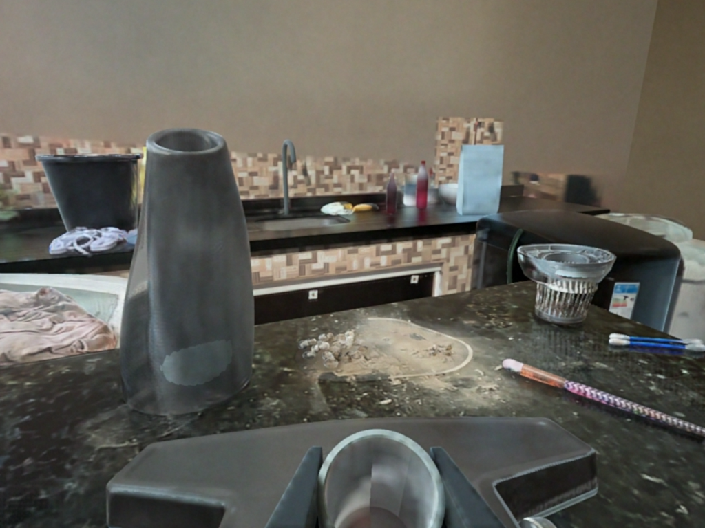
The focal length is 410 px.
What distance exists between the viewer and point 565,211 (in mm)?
1661

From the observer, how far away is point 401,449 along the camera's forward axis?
0.101m

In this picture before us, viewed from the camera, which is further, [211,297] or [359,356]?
[359,356]

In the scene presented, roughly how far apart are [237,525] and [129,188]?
1391 mm

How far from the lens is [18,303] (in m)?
0.743

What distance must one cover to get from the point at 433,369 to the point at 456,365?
21 mm

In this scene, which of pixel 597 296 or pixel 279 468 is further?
pixel 597 296

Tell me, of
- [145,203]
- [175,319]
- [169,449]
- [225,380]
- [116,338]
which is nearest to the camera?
[169,449]

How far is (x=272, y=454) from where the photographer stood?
20.0 cm

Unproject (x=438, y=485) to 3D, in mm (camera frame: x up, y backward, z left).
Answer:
(-49, -91, -19)

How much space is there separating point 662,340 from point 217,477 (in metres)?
0.396

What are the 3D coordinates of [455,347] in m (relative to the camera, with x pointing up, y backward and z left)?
(-0.075, -0.368, -0.092)

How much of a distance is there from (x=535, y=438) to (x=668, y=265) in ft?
4.582

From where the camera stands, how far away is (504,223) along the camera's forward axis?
145.0cm

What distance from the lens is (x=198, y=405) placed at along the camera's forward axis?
282mm

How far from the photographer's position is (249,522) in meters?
0.149

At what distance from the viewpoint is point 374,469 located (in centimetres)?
11.2
